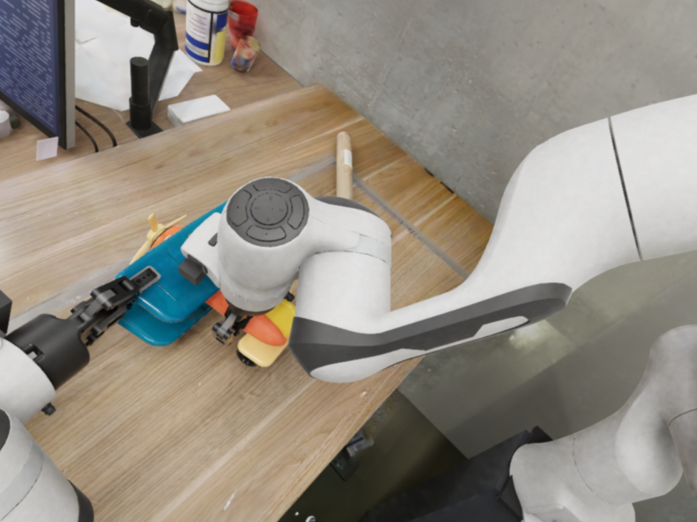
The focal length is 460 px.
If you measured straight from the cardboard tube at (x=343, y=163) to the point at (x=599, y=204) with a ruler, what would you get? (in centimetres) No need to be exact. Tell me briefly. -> Somewhere around 83 cm.
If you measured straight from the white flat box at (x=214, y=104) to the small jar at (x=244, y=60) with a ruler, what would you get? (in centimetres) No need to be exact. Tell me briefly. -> Somewhere around 23 cm.
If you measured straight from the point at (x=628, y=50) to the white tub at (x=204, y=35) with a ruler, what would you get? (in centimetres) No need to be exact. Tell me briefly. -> Somewhere around 99 cm.
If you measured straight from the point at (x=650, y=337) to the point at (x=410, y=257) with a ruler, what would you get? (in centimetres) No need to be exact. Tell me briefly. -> Somewhere around 61 cm.
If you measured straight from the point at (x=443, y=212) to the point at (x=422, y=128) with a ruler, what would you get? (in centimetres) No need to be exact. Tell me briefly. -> Somewhere around 24 cm.
